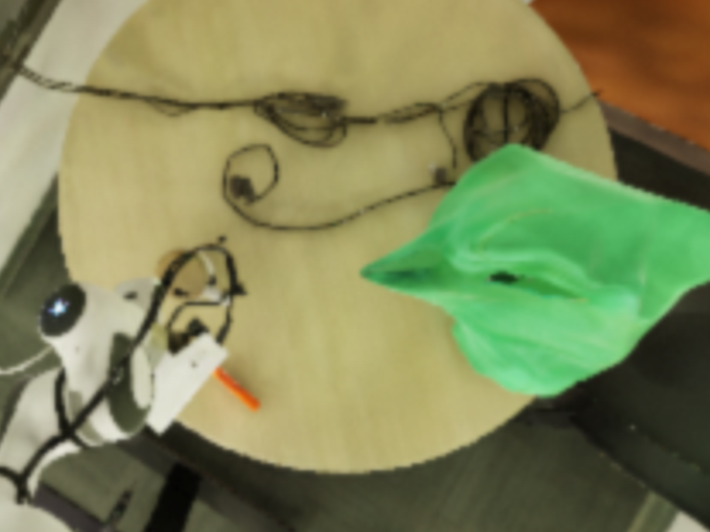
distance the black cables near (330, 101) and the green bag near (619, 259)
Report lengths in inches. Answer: Approximately 17.8 inches.
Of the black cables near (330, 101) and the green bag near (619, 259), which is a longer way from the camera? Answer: The black cables is further away.
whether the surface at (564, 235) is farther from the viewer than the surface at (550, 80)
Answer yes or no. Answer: no
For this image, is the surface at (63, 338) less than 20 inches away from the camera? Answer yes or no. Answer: no
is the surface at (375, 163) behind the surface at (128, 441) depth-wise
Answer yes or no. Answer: no
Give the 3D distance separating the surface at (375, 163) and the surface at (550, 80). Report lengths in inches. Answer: That's roughly 11.9 inches.
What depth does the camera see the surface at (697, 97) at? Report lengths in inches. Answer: About 65.3 inches.
